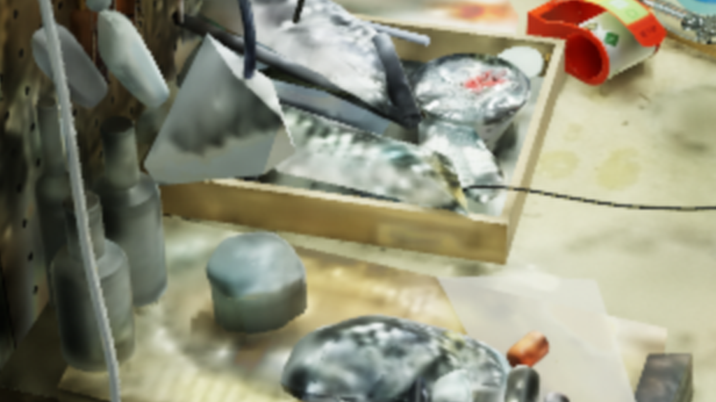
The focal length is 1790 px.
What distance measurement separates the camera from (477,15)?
1329 mm

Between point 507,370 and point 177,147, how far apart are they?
9.20 inches

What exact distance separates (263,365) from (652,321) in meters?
0.234

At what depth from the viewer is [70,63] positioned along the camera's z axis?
836 mm

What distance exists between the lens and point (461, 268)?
3.628 ft

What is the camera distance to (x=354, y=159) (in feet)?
3.657

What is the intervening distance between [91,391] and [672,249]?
0.371 m

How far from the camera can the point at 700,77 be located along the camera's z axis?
4.142ft

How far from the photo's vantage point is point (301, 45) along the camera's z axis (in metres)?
1.203

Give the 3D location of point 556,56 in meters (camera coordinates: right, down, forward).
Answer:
(0.137, -0.099, 1.227)

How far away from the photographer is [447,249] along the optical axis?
111.1 cm

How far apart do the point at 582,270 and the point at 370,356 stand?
218 mm

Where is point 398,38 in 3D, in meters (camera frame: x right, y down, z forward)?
(0.029, -0.114, 1.251)

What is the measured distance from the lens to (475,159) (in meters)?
1.139
